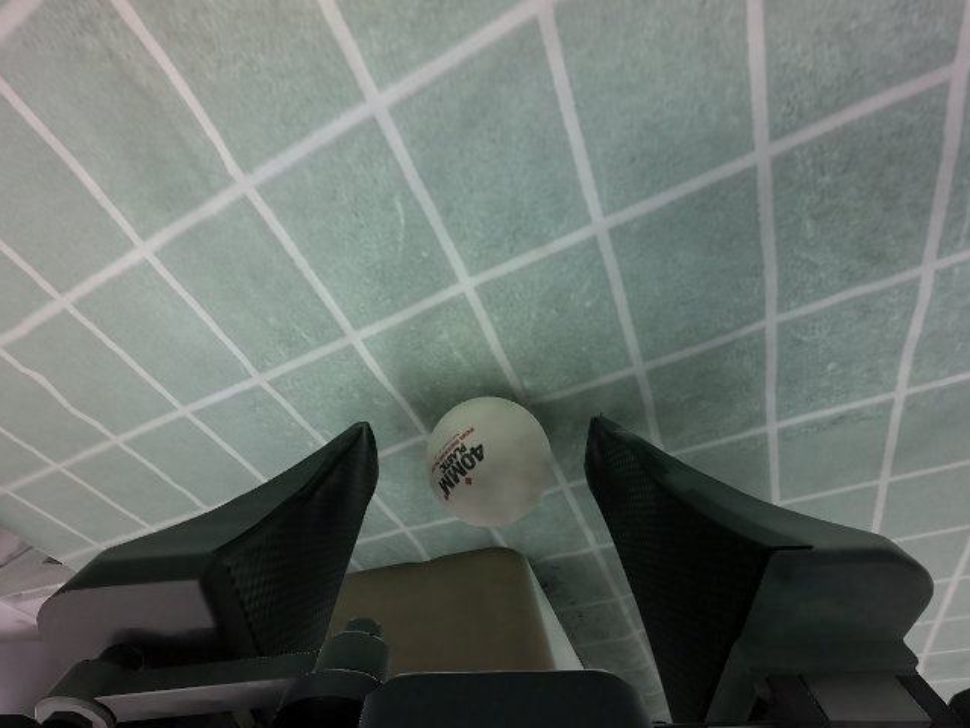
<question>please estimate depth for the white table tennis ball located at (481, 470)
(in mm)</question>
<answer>97</answer>
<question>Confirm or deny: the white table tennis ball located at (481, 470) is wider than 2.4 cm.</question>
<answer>Yes</answer>
